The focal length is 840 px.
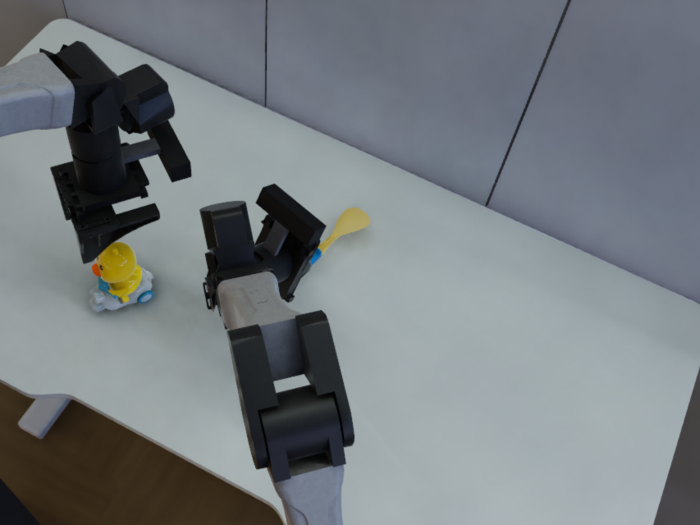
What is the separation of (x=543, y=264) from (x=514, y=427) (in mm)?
274

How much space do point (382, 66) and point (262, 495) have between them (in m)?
0.61

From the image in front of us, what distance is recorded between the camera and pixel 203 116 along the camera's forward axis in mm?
1376

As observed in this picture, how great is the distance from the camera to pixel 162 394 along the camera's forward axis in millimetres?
1123

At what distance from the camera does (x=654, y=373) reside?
1.21 metres

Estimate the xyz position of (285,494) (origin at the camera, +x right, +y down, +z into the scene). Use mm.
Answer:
(-58, 206, 744)

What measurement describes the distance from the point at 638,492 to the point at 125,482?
111.7cm

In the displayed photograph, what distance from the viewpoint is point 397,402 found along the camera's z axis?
3.771ft

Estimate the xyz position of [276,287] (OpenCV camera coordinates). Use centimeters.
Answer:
(-8.1, 2.8, 92.4)

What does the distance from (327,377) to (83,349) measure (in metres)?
0.53

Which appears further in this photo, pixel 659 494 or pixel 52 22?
pixel 52 22

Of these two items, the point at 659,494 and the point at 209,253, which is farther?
the point at 659,494

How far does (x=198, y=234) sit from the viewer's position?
1.26 metres

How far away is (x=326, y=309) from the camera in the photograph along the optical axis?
121.3cm

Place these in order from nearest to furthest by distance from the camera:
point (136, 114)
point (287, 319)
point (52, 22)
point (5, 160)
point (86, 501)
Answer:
point (287, 319)
point (136, 114)
point (5, 160)
point (52, 22)
point (86, 501)

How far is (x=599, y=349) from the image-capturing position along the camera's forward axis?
1.22 m

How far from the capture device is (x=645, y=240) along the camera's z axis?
1.23 metres
